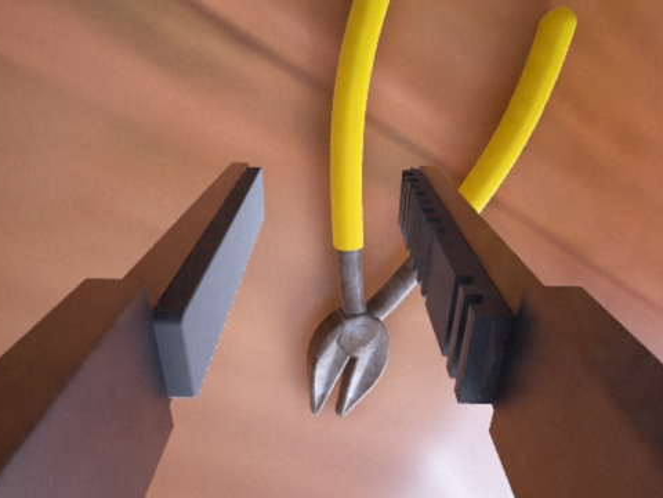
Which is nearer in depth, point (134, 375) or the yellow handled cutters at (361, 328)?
Point (134, 375)
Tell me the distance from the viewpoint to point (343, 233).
5.7 inches
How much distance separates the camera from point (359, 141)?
5.3 inches
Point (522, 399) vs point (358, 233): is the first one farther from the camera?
No
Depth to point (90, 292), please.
1.5 inches
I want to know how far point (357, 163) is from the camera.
5.4 inches
